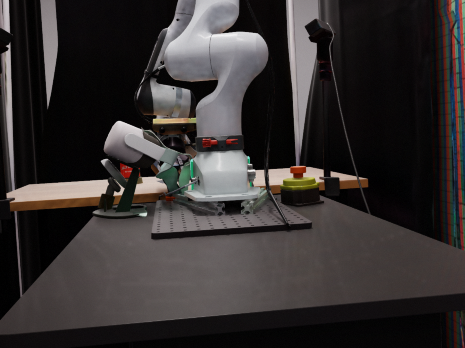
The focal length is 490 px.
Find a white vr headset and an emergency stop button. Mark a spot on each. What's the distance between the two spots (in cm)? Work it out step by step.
White vr headset: pixel (147, 144), depth ~ 115.8 cm
Emergency stop button: pixel (291, 187), depth ~ 120.8 cm
Offset across the image ~ 36.2 cm
Depth offset = 120.8 - 115.8 = 5.0 cm
Distance = sqrt(offset across the image**2 + depth offset**2) = sqrt(36.2**2 + 5.0**2) = 36.5 cm
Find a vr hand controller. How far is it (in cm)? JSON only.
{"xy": [115, 186], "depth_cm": 128.5}
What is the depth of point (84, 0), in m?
2.232
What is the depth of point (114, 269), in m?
0.722
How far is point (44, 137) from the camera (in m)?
2.257
